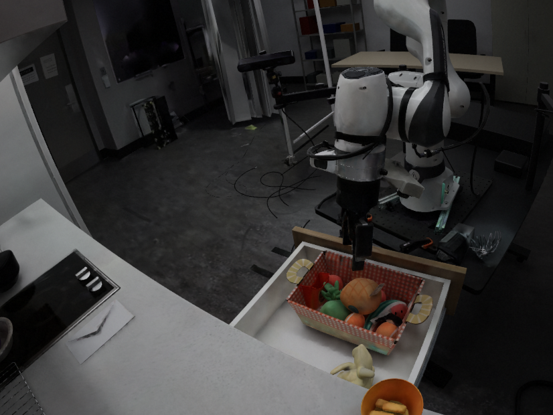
[request] For this image, determine the depth of the pineapple plushie seen at (365, 294).
(A) 45cm
(B) 66cm
[reply] (B)
[request] For this image, determine the depth of the white envelope seen at (89, 346).
(A) 28cm
(B) 58cm
[reply] (B)
[request] For this image, determine the depth of the spot at (382, 152).
(A) 51cm
(B) 74cm
[reply] (A)
[request] For this image, determine the depth of the spot at (269, 333).
(A) 176cm
(B) 76cm
(C) 268cm
(D) 116cm
[reply] (B)
[request] For this image, determine the depth of the red checkered basket seen at (341, 266).
(A) 80cm
(B) 282cm
(C) 150cm
(D) 43cm
[reply] (A)
[request] For this image, determine the depth of the spot at (36, 341).
(A) 25cm
(B) 16cm
(C) 38cm
(D) 59cm
[reply] (D)
